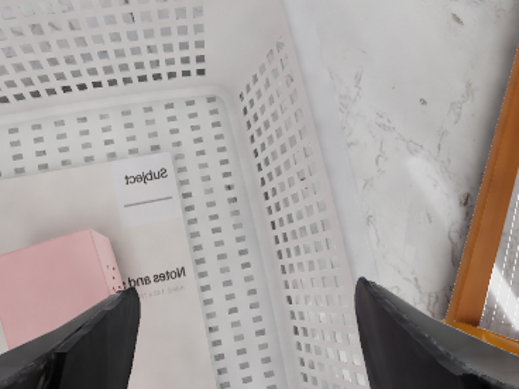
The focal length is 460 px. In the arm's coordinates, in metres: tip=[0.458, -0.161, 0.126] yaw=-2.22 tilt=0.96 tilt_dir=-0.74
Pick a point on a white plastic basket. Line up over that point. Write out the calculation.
White plastic basket: pixel (255, 4)
Where the gripper would land: (213, 280)
Gap right in the image ≈ 0.023 m
Gap up in the image ≈ 0.158 m
Image right, in the arm's axes = (cos(yaw), sin(yaw)) = (cos(-2.22), sin(-2.22)) = (-0.605, -0.797)
Image up, in the arm's axes = (-sin(yaw), cos(yaw)) = (0.797, -0.605)
Move = gap right × image right + gap up × image up = 0.023 × (-0.605, -0.797) + 0.158 × (0.797, -0.605) = (0.112, -0.114) m
New position = tip + move = (0.458, -0.161) + (0.112, -0.114) = (0.570, -0.275) m
Distance to move = √(0.112² + (-0.114)²) = 0.160 m
Lined up to begin with (within 0.02 m)? 0.160 ≥ 0.02, so no
